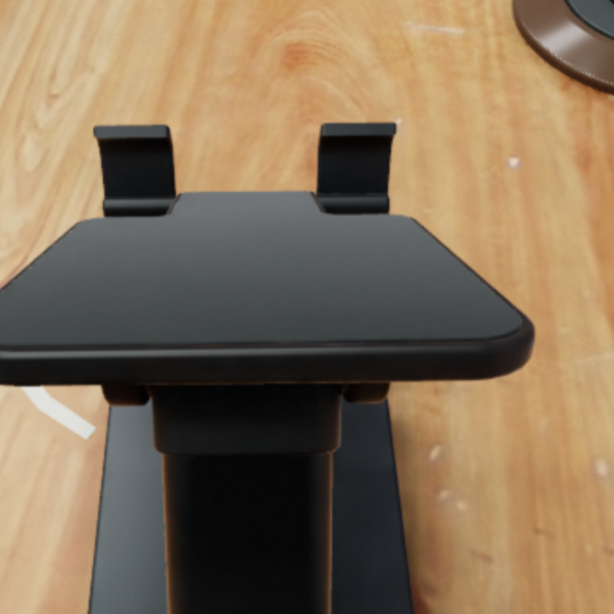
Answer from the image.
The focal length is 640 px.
3D dist pixel (360, 371) to the black phone stand at (245, 518) = 33 mm
farther from camera (the black phone stand at (245, 518) vs pixel (303, 128)) = pixel (303, 128)
pixel (360, 371) distance from lens = 65 mm
depth at pixel (14, 547) = 139 mm
extra camera distance pixel (285, 123) compared to pixel (597, 613) = 83 mm
